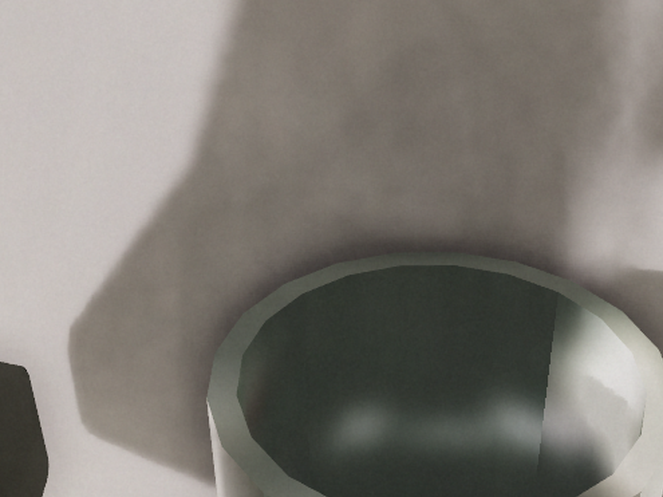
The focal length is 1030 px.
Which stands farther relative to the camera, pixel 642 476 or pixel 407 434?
pixel 407 434

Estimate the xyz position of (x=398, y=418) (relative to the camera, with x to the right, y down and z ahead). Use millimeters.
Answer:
(6, 15, 91)

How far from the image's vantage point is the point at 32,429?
3.32 inches

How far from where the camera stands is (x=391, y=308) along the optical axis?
0.09m

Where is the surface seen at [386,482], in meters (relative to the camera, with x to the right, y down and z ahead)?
(0.005, 0.022, 0.095)

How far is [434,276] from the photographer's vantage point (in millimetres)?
83

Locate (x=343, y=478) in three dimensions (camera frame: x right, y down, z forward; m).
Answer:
(0.001, 0.021, 0.093)

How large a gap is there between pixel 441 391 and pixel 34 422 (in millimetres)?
34

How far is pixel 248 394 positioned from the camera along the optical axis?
0.248ft

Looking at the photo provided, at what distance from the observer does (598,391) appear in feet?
0.26

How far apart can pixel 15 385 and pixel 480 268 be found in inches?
1.48

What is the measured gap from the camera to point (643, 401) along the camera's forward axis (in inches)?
2.73

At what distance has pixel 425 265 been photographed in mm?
83

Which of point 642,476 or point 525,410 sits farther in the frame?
point 525,410

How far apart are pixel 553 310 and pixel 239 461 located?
29 mm

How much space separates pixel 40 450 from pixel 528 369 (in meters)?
0.04

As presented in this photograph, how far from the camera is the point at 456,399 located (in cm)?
9.0

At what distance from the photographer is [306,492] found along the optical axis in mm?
61
